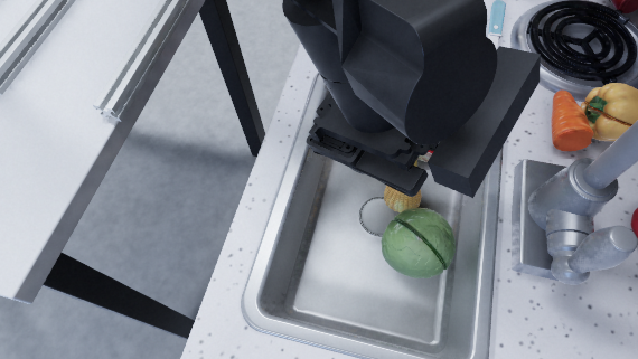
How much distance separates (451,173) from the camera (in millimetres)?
234

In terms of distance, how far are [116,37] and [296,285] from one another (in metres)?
0.324

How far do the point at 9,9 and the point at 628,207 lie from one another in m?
0.657

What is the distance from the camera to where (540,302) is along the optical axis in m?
0.317

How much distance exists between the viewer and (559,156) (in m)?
0.370

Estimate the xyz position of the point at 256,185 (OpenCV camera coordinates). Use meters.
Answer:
(-0.052, 0.004, 0.373)

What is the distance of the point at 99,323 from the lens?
926 millimetres

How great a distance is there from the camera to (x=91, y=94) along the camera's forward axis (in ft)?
1.415

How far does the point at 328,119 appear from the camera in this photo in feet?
1.072

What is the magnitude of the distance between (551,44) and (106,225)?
97.7 cm

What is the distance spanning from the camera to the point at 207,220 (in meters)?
1.016

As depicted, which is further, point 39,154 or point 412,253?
point 39,154

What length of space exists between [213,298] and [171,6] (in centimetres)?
30.8

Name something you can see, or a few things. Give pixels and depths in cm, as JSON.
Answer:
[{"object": "yellow bell pepper", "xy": [626, 103], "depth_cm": 33.4}, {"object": "green cabbage", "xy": [443, 241], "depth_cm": 35.5}, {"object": "orange carrot", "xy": [573, 120], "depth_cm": 35.1}]

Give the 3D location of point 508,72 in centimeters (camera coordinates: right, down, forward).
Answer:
(11.3, -6.4, 24.6)

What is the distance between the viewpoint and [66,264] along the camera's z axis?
47.1cm

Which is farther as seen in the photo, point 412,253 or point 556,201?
point 412,253
